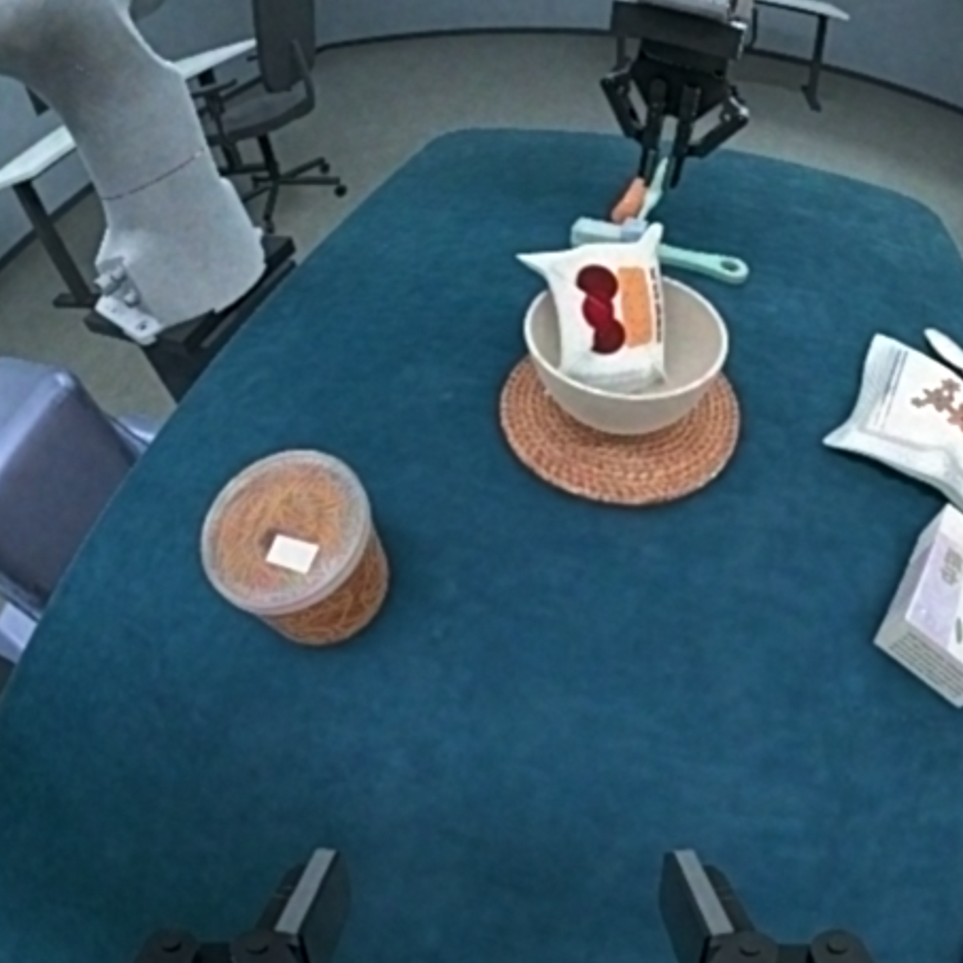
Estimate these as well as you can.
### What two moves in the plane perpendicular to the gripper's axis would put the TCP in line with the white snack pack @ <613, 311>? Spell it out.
six centimetres right, then twenty-one centimetres up

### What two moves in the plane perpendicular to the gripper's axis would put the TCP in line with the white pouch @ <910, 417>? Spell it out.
twenty-eight centimetres right, then fifteen centimetres up

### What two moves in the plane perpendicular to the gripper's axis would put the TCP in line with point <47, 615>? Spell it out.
thirty-three centimetres left, then one centimetre up

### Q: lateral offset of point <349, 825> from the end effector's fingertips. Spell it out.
eight centimetres left

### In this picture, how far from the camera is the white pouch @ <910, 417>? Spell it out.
thirty-two centimetres

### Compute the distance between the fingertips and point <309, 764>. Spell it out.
sixteen centimetres

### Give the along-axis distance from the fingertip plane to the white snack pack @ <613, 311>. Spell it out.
nineteen centimetres

